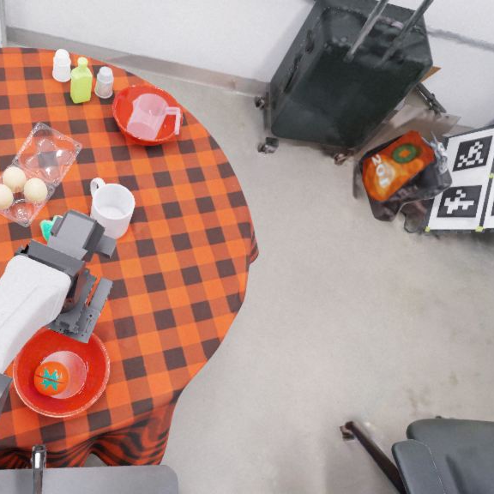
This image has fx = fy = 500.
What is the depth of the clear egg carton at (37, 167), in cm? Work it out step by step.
Actual size ≈ 21.5 cm
Endpoints: (2, 215), (62, 134)
Size in the image = √((62 - 2)² + (215 - 134)²) = 101 px
Distance = focal length · actual size / size in the image = 500 · 21.5 / 101 = 106.4 cm
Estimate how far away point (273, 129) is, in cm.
215.9
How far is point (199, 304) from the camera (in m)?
1.058
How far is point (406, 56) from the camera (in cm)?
181.4
